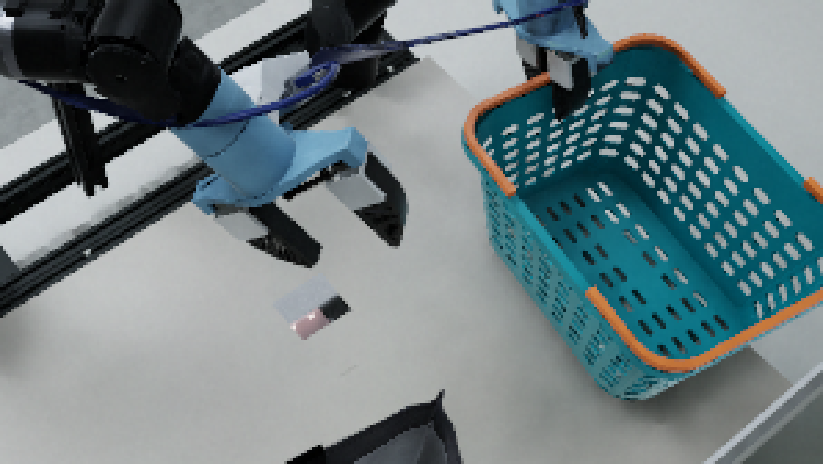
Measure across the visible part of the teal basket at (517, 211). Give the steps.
True size ≈ 27.6 cm
Edge pixels: (532, 297), (753, 127)
Size in the image = √((753 - 532)² + (297 - 127)²) = 279 px
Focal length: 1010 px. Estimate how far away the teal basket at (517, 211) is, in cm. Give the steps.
Distance from the camera = focal length · true size / size in the image = 1010 · 27.6 / 279 = 99.9 cm
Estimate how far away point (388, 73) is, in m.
1.282
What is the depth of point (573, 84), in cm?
100.8
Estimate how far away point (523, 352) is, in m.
1.091
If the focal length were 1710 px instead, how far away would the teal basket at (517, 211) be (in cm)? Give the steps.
Distance from the camera = focal length · true size / size in the image = 1710 · 27.6 / 279 = 169.2 cm
